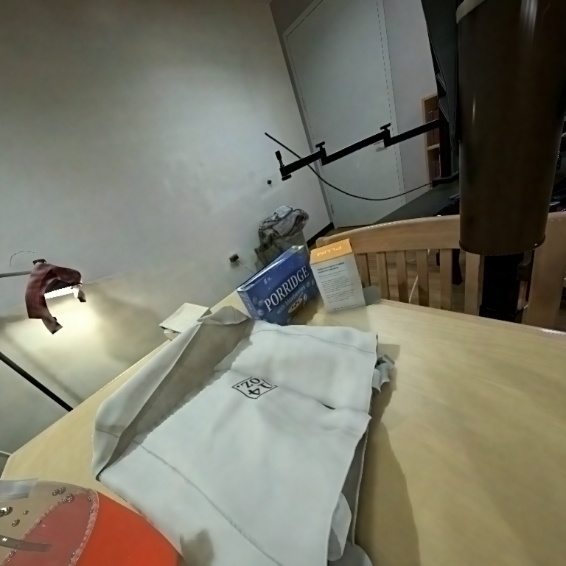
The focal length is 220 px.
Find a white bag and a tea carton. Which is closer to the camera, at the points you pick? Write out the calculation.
White bag: pixel (267, 456), depth ≈ 22.5 cm
Tea carton: pixel (340, 297), depth ≈ 47.5 cm
Comparison: 22.5 < 47.5
Closer to the camera: white bag
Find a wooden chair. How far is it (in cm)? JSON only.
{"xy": [413, 231], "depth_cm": 49.5}
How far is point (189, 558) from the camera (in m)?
0.18
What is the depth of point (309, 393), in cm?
32.6
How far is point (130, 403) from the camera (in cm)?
29.4
